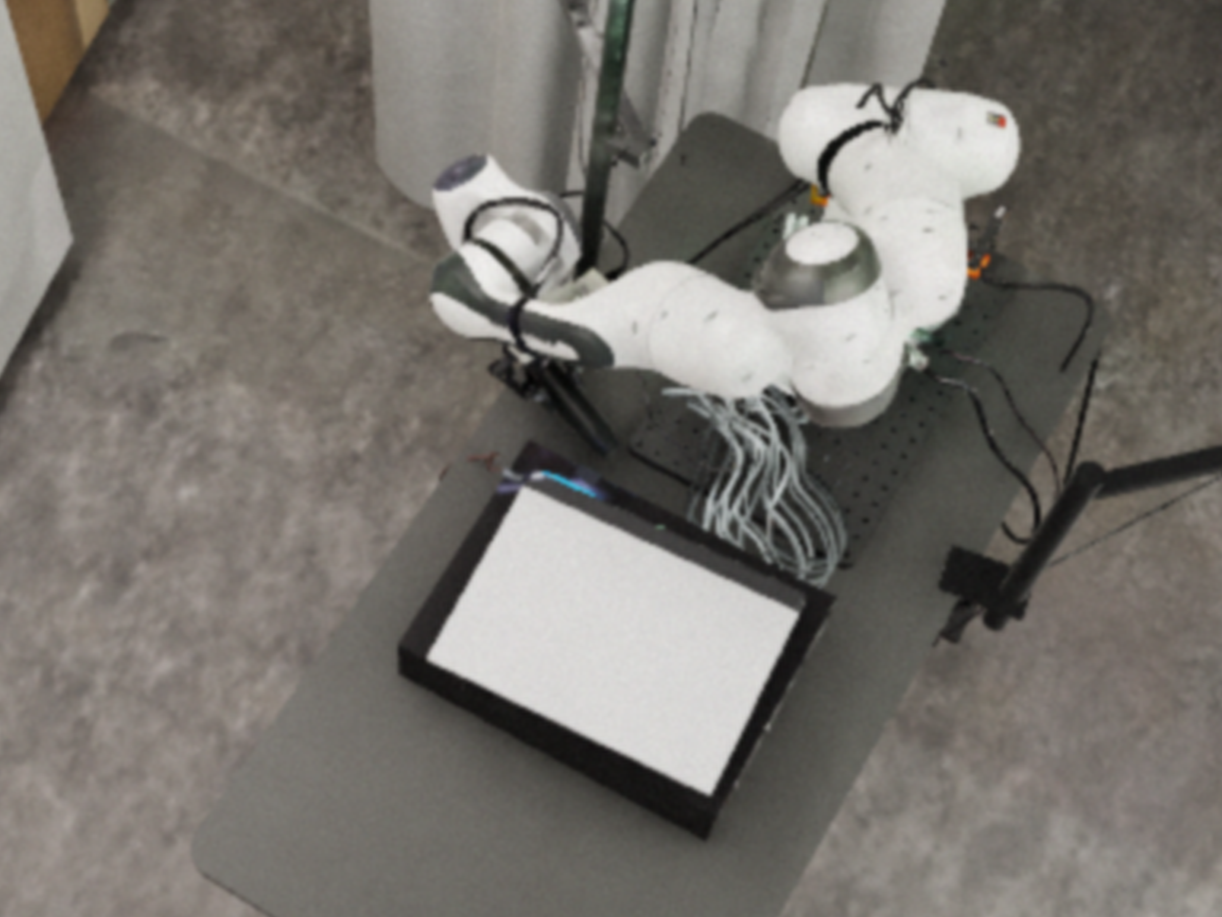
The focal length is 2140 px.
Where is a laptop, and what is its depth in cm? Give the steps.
Location: (685, 625)
Endpoints: (481, 562), (760, 696)
Size in the image = sqrt((760 - 481)**2 + (696 - 562)**2) = 310 px
Physical size ~ 34.0 cm
Distance = focal length * physical size / size in the image = 2140 * 34.0 / 310 = 234.7 cm
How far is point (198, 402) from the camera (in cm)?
358.2
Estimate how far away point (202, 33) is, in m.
3.881
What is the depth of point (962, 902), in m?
3.255
